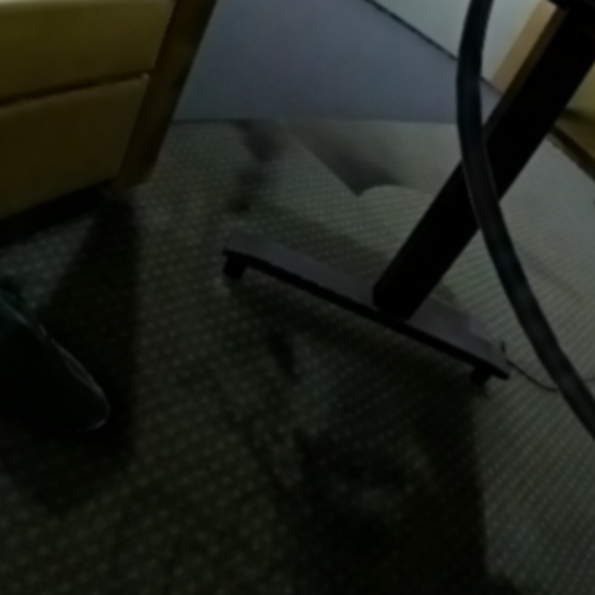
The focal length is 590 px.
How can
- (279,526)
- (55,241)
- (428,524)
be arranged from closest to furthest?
1. (279,526)
2. (428,524)
3. (55,241)

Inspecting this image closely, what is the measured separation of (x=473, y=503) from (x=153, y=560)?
576 mm

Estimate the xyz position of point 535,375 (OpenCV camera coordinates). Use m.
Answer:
(0.581, 0.188, 1.354)

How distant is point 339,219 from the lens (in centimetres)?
143.9

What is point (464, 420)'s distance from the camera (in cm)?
111.4

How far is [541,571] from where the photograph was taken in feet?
3.032

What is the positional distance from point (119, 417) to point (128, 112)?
468mm

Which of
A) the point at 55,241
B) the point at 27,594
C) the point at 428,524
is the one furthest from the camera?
the point at 55,241

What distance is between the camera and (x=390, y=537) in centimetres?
84.5

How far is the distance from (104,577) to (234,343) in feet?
1.517

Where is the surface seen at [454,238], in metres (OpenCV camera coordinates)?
(0.271, -0.100, 0.991)

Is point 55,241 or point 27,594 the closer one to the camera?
point 27,594

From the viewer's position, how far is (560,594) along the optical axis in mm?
904

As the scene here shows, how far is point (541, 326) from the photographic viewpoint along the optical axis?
0.202 meters

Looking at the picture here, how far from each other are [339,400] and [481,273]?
765mm

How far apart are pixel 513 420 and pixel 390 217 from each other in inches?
25.33

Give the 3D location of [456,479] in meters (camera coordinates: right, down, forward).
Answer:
(0.287, 0.319, 0.994)

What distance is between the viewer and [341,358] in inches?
42.54

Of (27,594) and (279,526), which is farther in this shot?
(279,526)

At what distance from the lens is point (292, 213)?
53.55 inches

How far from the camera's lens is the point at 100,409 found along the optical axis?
736 mm

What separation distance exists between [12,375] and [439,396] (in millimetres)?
789
